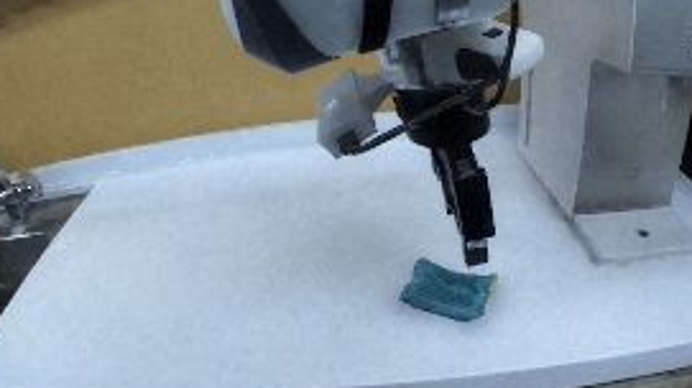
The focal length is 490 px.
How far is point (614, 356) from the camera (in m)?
0.464
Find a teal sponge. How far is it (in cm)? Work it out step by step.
Position in the image: (455, 289)
Opposite edges: (411, 283), (487, 299)
Apparent size = √((487 − 411)² + (299 − 283)²) = 78 px
Actual size ≈ 9.1 cm
Distance from the camera = focal length × actual size ÷ apparent size = 490 × 9.1 ÷ 78 = 57.2 cm
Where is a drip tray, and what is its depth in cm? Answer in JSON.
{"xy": [665, 231], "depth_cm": 57.9}
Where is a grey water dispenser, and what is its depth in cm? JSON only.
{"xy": [631, 93], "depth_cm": 52.4}
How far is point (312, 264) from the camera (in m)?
0.658
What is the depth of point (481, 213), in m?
0.367
